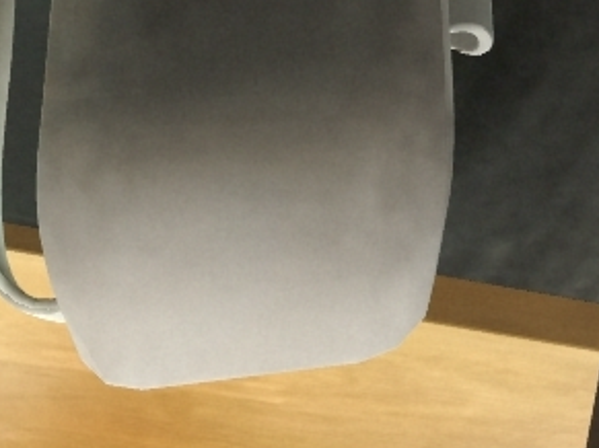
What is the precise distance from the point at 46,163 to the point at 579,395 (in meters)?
0.449

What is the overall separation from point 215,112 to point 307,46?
1.4cm

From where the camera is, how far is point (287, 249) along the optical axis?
0.597 feet

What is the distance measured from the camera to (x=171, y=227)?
0.182 meters

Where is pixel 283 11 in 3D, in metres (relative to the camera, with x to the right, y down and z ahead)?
(-0.002, -0.027, 0.184)

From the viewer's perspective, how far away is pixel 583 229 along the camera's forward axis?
167.9 cm

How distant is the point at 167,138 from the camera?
0.181m

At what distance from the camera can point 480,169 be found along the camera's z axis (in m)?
1.600

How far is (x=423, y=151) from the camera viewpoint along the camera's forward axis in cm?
17.8

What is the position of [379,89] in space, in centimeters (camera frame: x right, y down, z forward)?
(1.0, -1.6, 17.7)

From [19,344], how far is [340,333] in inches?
15.51

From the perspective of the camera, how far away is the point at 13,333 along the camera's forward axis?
1.877ft

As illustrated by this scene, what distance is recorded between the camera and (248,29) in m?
0.184

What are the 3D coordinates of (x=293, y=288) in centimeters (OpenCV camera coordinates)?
(-0.1, 0.8, 18.8)

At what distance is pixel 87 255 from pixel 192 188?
0.057ft

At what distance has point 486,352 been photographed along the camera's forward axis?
58.1cm
